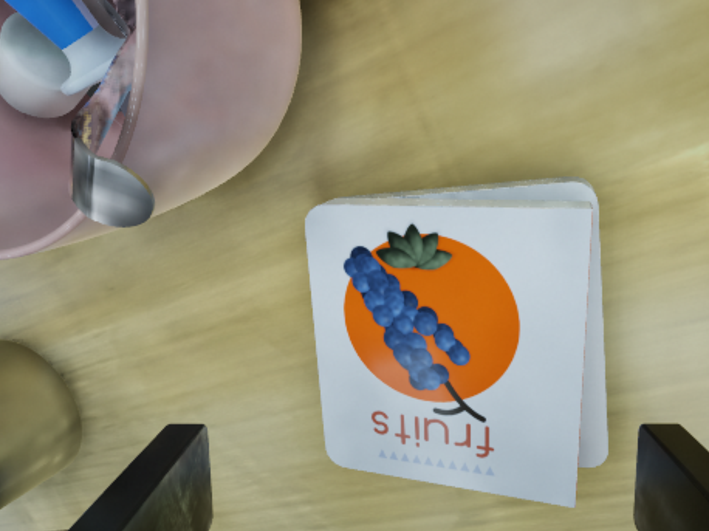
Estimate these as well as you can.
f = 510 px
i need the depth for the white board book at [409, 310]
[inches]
about 6.6 inches
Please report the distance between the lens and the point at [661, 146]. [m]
about 0.147 meters
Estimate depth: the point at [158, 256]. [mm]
about 235 millimeters
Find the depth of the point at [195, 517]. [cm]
about 9.5 centimeters
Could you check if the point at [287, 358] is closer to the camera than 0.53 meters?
yes
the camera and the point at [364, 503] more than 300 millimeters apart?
no
